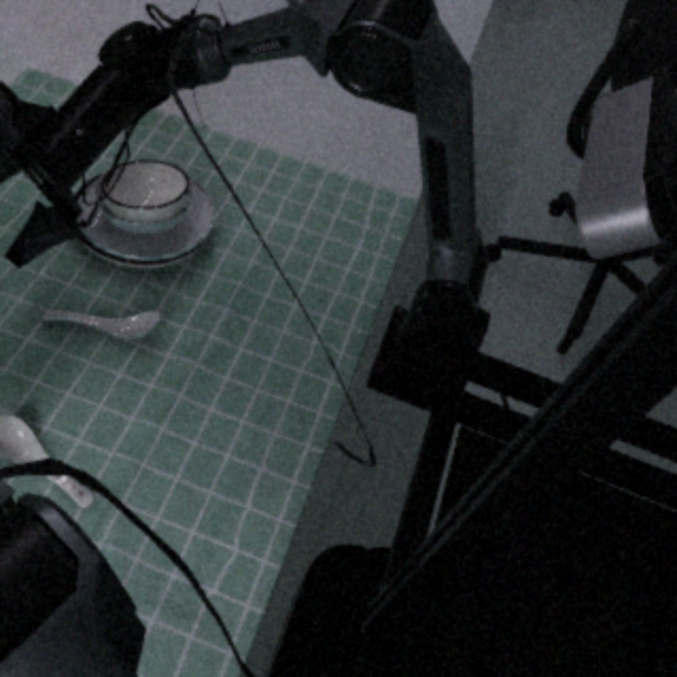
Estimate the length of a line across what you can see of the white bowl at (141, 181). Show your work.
Real size ≈ 11.3 cm
Edges: (99, 191), (191, 191)
Size in pixels = 191 - 99 = 92 px
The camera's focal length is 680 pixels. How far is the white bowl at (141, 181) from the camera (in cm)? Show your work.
Distance = focal length · real size / size in pixels = 680 · 11.3 / 92 = 83.5 cm
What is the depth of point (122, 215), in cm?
84.2
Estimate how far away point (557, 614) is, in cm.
74.0
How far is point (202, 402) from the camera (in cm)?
78.1
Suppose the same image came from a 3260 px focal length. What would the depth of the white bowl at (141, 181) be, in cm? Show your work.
Distance = focal length · real size / size in pixels = 3260 · 11.3 / 92 = 400.4 cm
